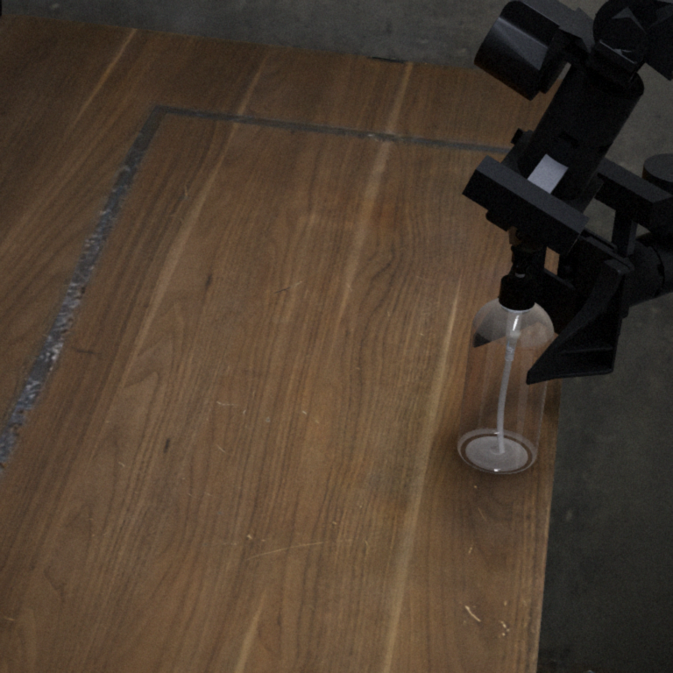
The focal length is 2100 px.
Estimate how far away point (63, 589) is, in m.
1.624
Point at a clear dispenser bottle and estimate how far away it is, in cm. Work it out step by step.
Position in the image: (485, 413)
Endpoints: (464, 382), (545, 391)
Apparent size = √((545 - 464)² + (391 - 382)²) = 81 px
True size ≈ 6.9 cm
Distance = focal length · true size / apparent size = 2100 · 6.9 / 81 = 178.9 cm
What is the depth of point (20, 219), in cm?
214.2
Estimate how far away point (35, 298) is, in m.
2.006
